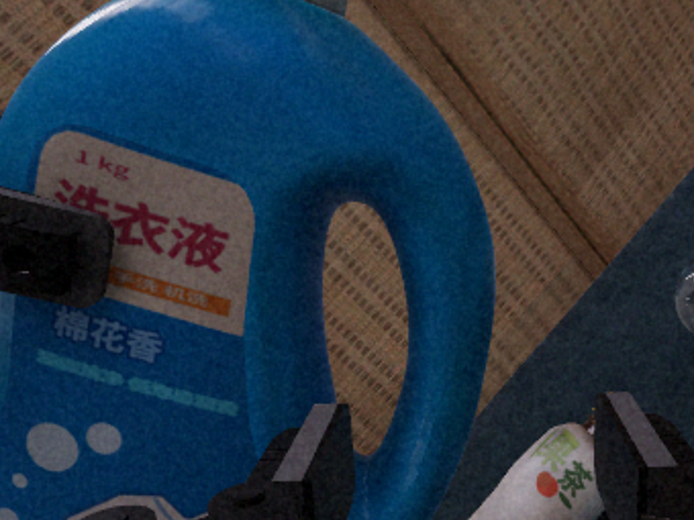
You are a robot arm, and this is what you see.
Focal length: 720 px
Point (443, 486) or point (394, 176), farther from camera?
point (443, 486)
Along the viewing direction, how far away is point (586, 396) in mm? Don't use digits.
five hundred fifty-seven millimetres
How far apart are point (560, 202) and point (411, 70) in real space, point to point in mm? Don't use digits.
two hundred sixty-three millimetres
Between point (443, 486) and point (586, 396), what's the distance in mm? Don't use digits.
three hundred ninety-five millimetres
What is the distance between the camera and point (560, 202) in mm? Don't use digits.
nine hundred thirty-one millimetres
